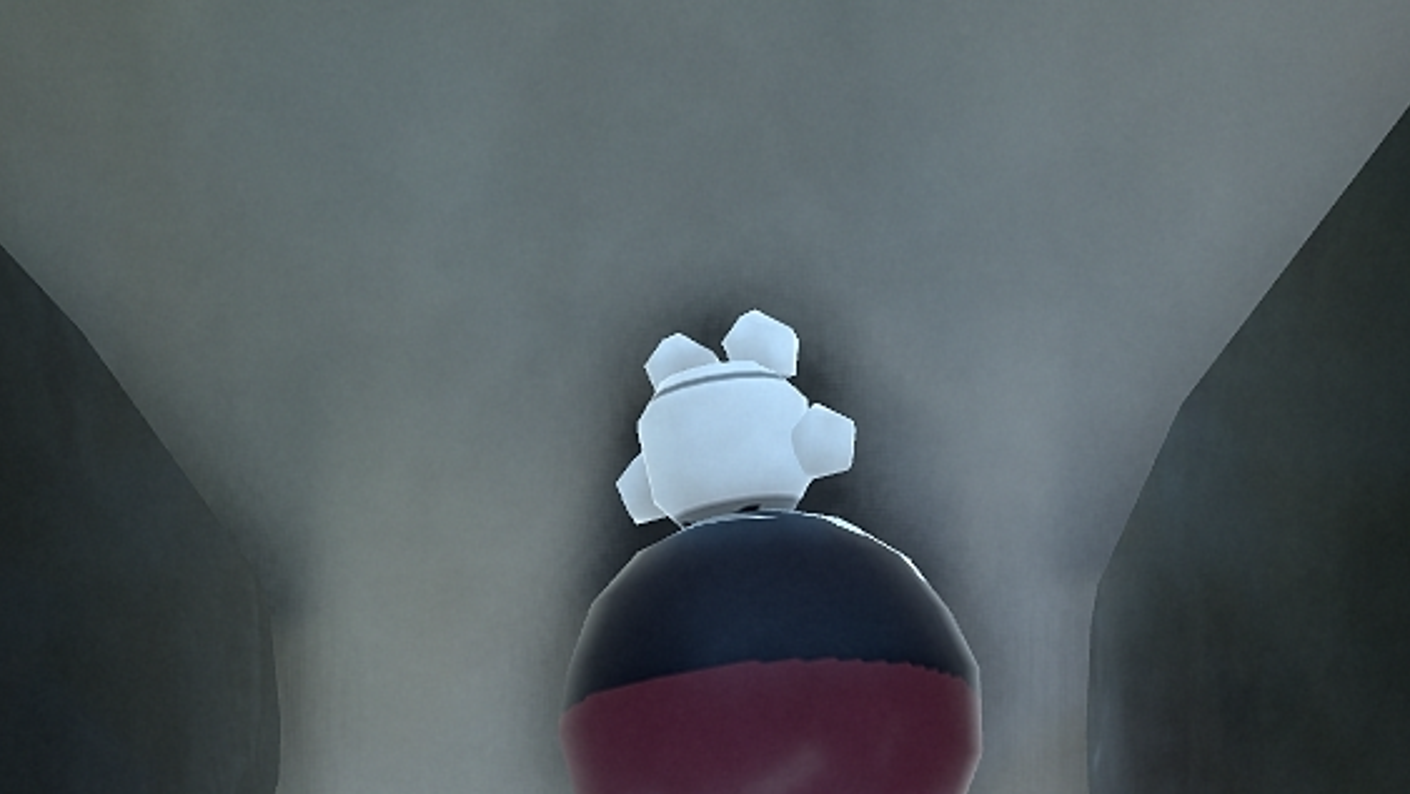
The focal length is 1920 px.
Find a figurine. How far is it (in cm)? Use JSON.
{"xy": [745, 730], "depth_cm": 8.6}
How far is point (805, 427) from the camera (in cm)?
9.6
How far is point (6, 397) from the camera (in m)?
0.061
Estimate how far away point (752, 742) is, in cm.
8.6
